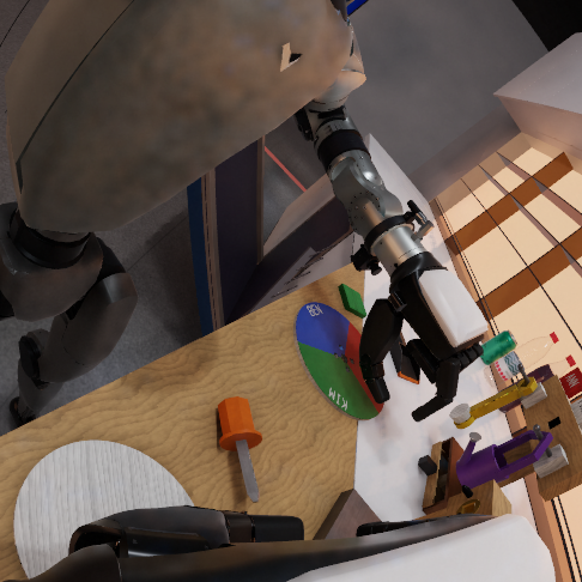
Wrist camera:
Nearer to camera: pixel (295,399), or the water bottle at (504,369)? pixel (295,399)
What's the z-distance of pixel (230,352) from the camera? 34.7 cm
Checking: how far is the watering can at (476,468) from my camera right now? 33.8 cm
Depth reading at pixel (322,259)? 106.5 cm
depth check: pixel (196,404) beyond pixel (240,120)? yep
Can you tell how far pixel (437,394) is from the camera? 36.4 cm
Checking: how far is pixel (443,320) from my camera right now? 35.5 cm
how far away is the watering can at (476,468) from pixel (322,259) 78.2 cm
